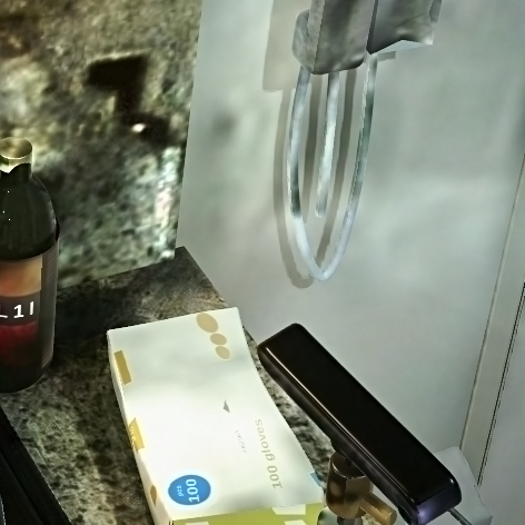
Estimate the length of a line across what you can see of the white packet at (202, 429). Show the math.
Real size ≈ 14.0 cm
Endpoints: (132, 451), (276, 408)
Size in the image = √((276 − 132)² + (451 − 408)²) = 150 px
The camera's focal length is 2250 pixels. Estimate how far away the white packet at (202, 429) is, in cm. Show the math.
Depth = focal length × real size ÷ size in the image = 2250 × 14.0 ÷ 150 = 210.0 cm
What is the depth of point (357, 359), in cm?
253.1
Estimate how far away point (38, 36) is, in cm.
197.2
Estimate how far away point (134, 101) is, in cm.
207.1
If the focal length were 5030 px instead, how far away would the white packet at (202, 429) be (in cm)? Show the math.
Depth = focal length × real size ÷ size in the image = 5030 × 14.0 ÷ 150 = 469.5 cm
